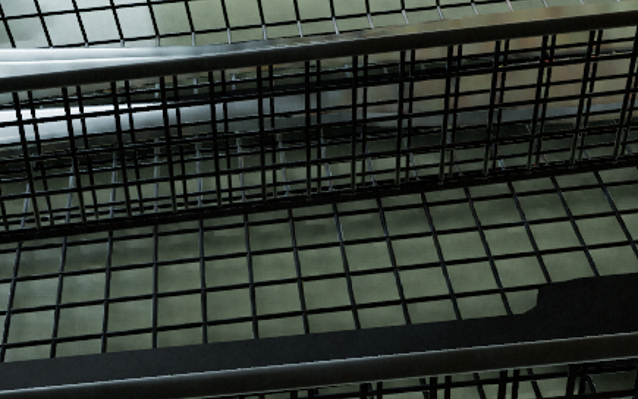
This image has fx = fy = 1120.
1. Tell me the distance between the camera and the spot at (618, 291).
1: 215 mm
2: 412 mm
1: 215 mm
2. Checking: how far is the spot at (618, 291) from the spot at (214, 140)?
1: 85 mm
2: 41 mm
1: 85 mm
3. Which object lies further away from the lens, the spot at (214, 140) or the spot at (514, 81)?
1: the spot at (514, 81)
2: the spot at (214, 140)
1: the spot at (514, 81)
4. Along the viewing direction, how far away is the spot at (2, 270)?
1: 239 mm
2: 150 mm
1: 239 mm
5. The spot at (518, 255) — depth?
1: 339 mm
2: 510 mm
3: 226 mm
3: 226 mm
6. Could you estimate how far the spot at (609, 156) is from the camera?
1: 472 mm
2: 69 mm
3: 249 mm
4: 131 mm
3: 249 mm
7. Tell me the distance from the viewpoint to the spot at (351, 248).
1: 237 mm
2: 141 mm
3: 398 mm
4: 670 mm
1: 237 mm
